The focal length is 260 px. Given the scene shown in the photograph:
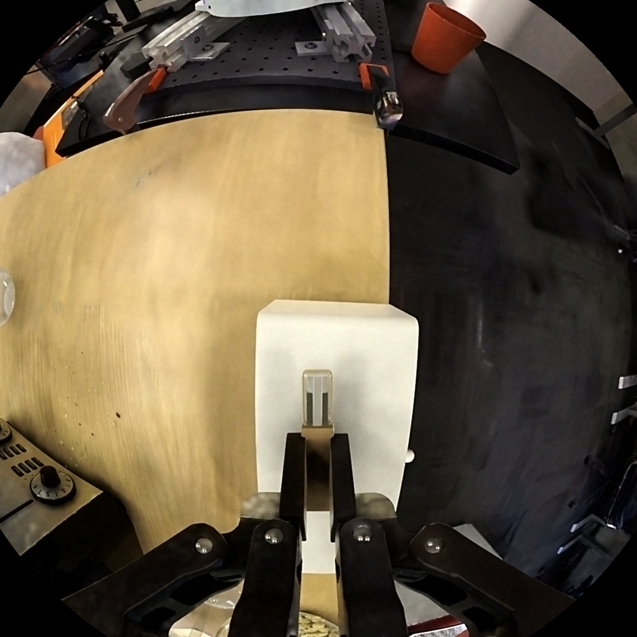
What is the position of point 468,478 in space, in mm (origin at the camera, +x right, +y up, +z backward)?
(686, -732, -915)

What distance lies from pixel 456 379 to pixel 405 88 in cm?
98.7

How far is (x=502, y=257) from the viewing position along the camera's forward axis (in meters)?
0.95

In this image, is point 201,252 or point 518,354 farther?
point 518,354

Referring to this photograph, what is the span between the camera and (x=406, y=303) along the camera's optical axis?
929mm

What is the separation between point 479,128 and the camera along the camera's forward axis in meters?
0.20

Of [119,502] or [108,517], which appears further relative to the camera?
[119,502]

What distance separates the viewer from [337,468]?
0.08m

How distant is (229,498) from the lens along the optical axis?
0.550 feet

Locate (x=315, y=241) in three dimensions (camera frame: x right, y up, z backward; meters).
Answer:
(-0.002, 0.053, -0.175)

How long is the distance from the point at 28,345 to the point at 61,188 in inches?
7.16

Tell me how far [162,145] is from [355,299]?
222mm

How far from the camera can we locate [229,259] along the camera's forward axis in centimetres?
17.3

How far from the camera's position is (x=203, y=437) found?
0.17 metres

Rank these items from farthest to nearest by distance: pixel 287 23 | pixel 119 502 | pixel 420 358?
pixel 420 358 > pixel 287 23 > pixel 119 502

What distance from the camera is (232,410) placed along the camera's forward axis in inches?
6.70

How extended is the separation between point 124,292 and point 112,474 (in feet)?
0.57
